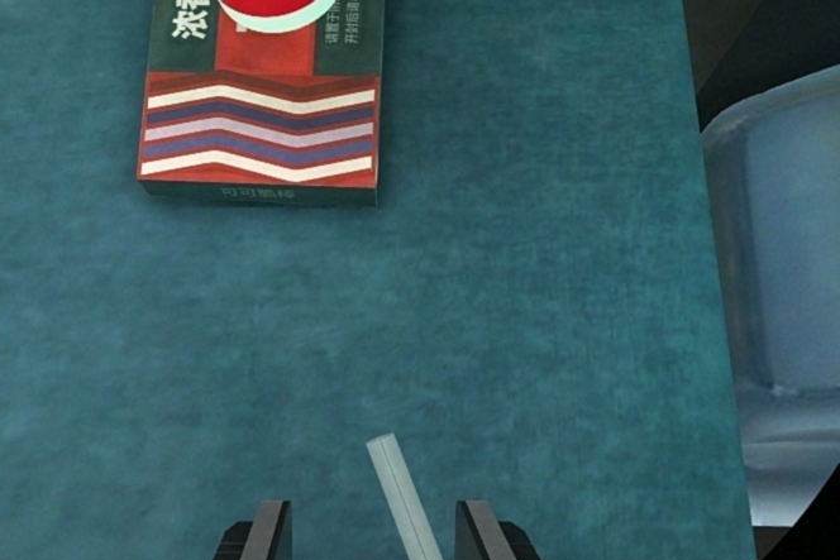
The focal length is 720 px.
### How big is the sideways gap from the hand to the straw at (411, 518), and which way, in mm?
My estimate is 15 millimeters to the right.

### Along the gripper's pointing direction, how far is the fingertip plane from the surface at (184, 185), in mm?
That'd be 139 millimeters.

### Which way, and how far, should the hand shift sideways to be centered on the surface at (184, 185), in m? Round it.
Close to 0.07 meters to the left.

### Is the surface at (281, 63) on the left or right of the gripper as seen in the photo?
Left, as far as I can tell.

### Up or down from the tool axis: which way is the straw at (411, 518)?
Move down.

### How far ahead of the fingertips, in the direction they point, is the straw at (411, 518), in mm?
Roughly 82 millimeters ahead of the tips.

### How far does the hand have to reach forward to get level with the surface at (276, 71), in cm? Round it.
Close to 15 centimeters.

